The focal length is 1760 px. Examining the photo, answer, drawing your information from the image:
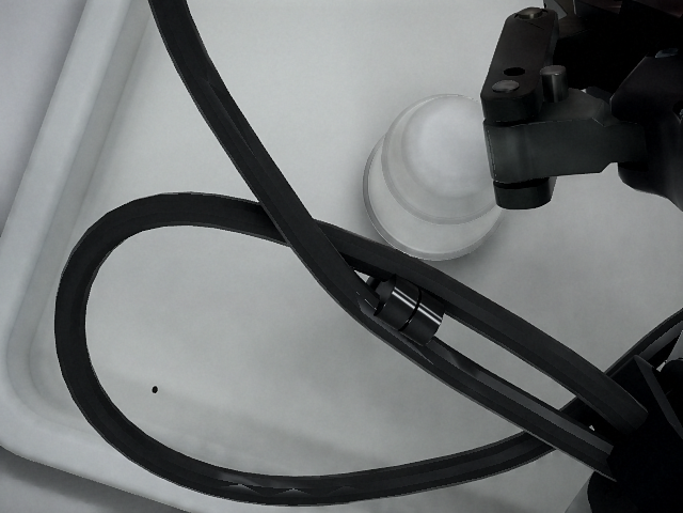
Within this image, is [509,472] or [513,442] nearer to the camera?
[513,442]

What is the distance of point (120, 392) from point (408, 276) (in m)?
0.28

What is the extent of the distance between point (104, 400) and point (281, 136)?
0.823 feet

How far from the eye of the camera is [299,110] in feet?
1.80

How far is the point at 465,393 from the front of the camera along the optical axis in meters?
0.28

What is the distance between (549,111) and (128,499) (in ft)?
0.76

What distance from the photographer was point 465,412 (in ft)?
1.76

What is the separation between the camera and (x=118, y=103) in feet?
1.79

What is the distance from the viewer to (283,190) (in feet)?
0.89

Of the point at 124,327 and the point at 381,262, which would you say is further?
the point at 124,327

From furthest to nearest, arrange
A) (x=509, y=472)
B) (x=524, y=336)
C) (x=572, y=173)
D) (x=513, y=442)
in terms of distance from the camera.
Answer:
(x=509, y=472) → (x=572, y=173) → (x=513, y=442) → (x=524, y=336)

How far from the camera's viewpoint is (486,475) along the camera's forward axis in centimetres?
30.5

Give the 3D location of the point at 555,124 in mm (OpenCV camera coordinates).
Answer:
(43, -27, 357)

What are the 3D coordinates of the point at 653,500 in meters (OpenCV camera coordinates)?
(0.047, 0.036, 0.264)

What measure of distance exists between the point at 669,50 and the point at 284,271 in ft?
0.65

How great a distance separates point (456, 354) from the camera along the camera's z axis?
0.28 m

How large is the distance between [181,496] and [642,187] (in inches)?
8.06

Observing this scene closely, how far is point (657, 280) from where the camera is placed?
0.54m

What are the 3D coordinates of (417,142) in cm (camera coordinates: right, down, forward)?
(2.1, -3.1, 47.5)

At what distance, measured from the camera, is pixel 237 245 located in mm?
543

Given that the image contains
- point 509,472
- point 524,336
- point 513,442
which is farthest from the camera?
point 509,472

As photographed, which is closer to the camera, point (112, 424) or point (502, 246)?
point (112, 424)

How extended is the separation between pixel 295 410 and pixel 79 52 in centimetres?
12.5
